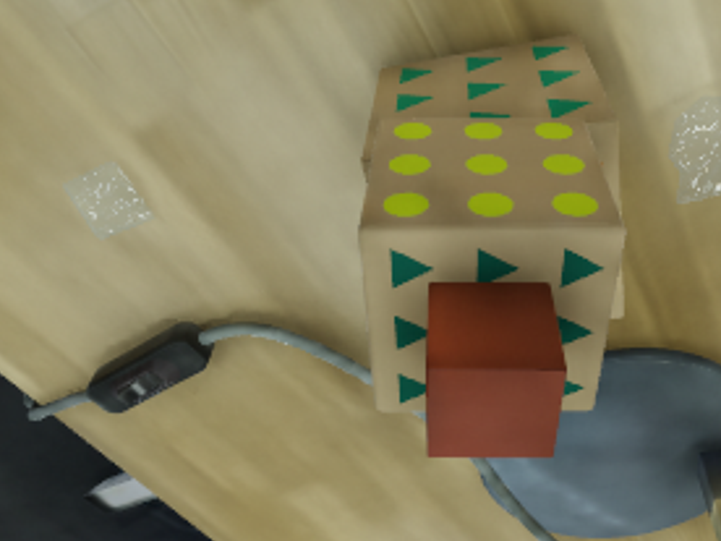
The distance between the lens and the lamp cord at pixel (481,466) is 12.8 inches.
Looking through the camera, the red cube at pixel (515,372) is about 4.7 inches away.
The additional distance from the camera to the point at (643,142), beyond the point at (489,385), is 4.9 inches.
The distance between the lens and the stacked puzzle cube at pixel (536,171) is 5.9 inches.
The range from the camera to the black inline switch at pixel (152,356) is 12.5 inches.
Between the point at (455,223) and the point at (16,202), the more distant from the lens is the point at (16,202).
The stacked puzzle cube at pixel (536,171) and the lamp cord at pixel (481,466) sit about 8.3 inches from each other.
